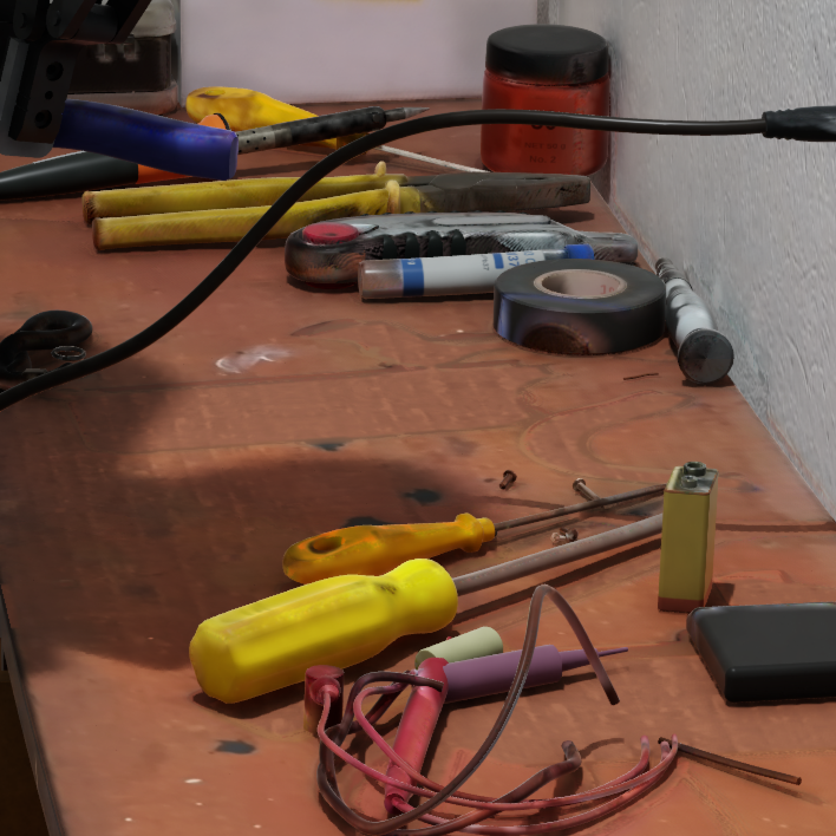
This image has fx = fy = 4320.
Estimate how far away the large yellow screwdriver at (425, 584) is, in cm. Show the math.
Real span: about 2.5 cm
Endpoints: (417, 558), (439, 629)
Span in pixels = sqrt((439 - 417)^2 + (629 - 558)^2) = 74 px
Depth = focal length * real span / span in pixels = 4320 * 2.5 / 74 = 145.9 cm
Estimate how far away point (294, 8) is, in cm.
206.4
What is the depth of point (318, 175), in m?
1.524
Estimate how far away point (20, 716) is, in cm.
142.0
